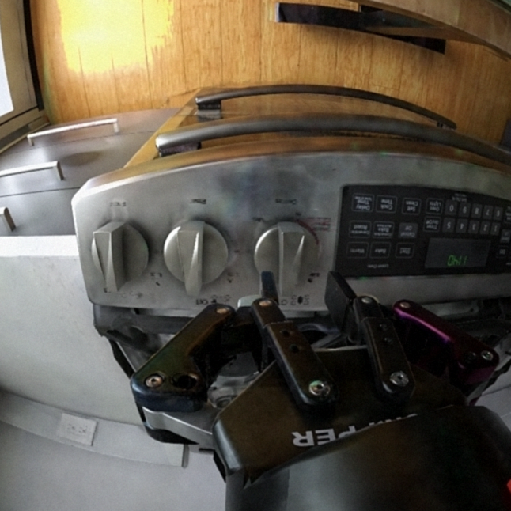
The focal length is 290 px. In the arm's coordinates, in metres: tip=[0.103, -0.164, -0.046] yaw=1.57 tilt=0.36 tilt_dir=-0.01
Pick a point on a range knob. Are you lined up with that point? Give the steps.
Range knob: pixel (295, 242)
Spot straight below the gripper: (291, 248)
Gap right in the image ≈ 0.002 m
Gap up in the image ≈ 0.004 m
Image right, in the arm's axes = (cos(yaw), sin(yaw)) = (cos(1.57), sin(1.57)) = (0.001, 1.000)
Image up, in the arm's axes = (-sin(yaw), cos(yaw)) = (-1.000, 0.001)
Move = gap right × image right + gap up × image up = 0.002 × (0.001, 1.000) + 0.004 × (-1.000, 0.001) = (-0.004, 0.002) m
New position = tip + move = (0.103, -0.164) + (-0.004, 0.002) = (0.099, -0.162) m
Distance to move = √((-0.004)² + 0.002²) = 0.004 m
Lined up (within 0.02 m)? 0.004 < 0.02, so yes
